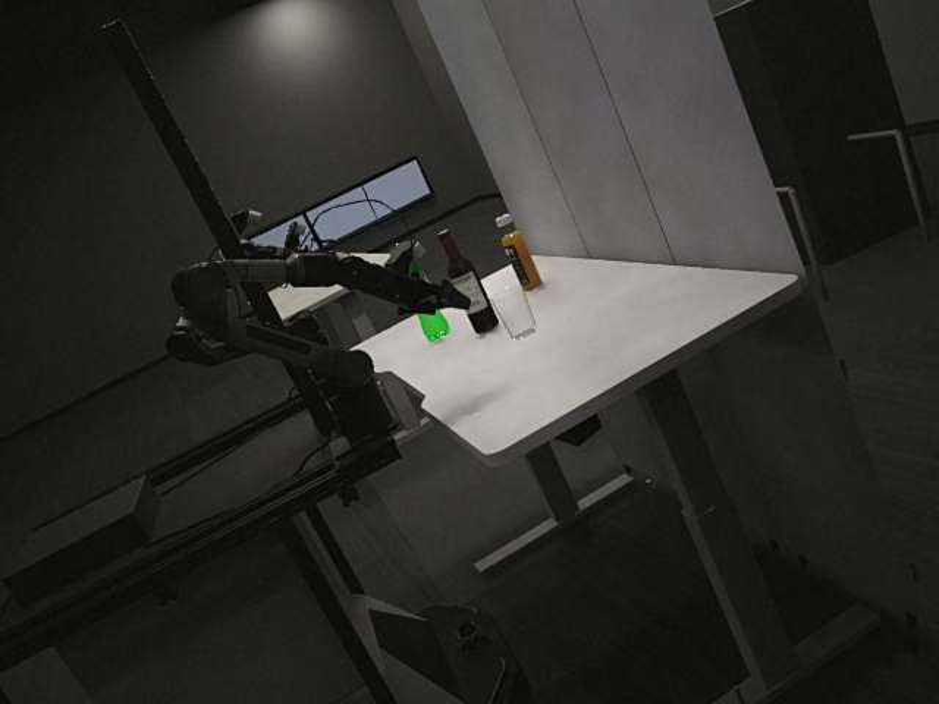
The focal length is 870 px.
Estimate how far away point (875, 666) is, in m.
1.60
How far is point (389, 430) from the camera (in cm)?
150.5
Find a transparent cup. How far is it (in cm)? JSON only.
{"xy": [520, 320], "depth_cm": 176.1}
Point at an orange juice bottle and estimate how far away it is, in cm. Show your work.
Pixel: (521, 267)
Endpoints: (505, 224), (534, 288)
Apparent span = √((534 − 505)² + (288 − 224)²) = 70 px
True span ≈ 17.1 cm
Distance from the camera = focal length × true span / apparent span = 870 × 17.1 / 70 = 212.5 cm
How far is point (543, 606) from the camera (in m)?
2.24
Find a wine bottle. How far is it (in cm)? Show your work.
Pixel: (457, 270)
Endpoints: (447, 240), (489, 331)
Apparent span = √((489 − 447)² + (331 − 240)²) = 100 px
True span ≈ 22.2 cm
Distance from the camera = focal length × true span / apparent span = 870 × 22.2 / 100 = 193.1 cm
